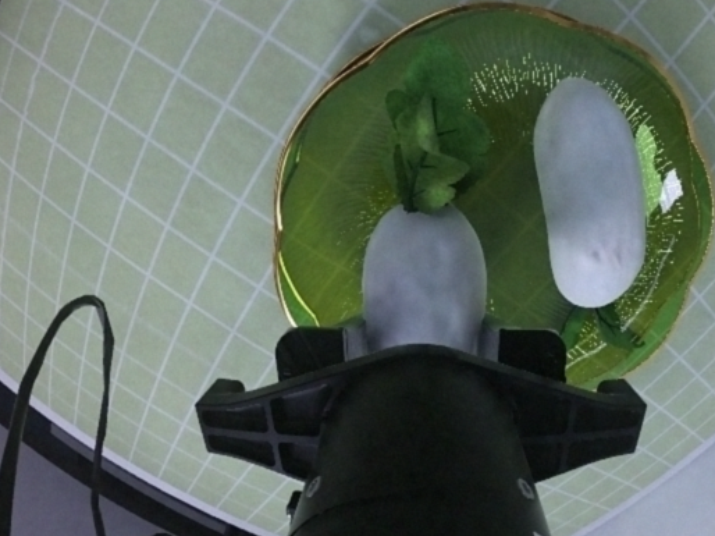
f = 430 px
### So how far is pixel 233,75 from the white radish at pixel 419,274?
170mm

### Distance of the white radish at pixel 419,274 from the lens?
158mm

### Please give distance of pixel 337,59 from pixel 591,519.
546mm

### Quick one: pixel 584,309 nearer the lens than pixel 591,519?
Yes

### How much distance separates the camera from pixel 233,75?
234mm

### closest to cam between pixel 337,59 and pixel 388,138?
Pixel 388,138

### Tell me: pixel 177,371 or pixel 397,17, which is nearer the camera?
Pixel 397,17

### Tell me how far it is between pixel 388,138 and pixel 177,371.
291mm

